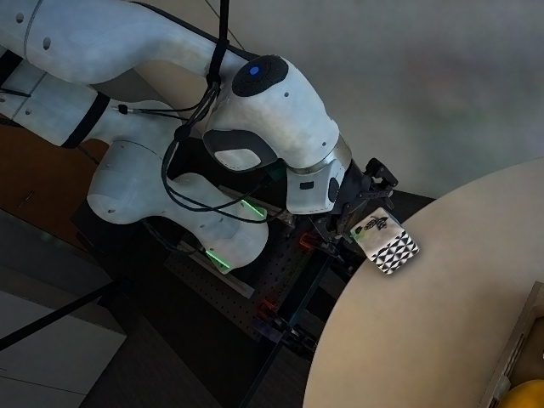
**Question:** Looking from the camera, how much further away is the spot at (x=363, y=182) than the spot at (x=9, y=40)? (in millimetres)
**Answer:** 168

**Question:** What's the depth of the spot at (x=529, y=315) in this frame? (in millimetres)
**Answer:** 508

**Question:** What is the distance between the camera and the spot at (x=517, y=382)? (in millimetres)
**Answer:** 513

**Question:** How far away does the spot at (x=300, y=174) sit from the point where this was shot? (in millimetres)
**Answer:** 509

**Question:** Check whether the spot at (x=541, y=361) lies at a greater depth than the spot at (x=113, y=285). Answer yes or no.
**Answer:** no

